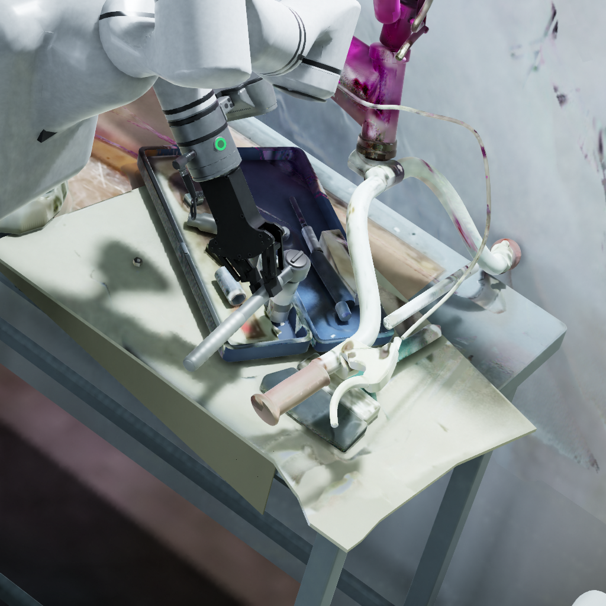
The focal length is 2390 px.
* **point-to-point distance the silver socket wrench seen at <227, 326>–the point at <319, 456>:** 0.2 m
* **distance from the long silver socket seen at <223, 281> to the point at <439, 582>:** 0.6 m
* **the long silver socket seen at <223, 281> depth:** 2.7 m
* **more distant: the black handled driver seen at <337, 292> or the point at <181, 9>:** The black handled driver seen at <337, 292>
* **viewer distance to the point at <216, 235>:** 2.6 m
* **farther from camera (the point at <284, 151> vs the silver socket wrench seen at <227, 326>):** The point at <284, 151>
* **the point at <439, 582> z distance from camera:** 3.1 m
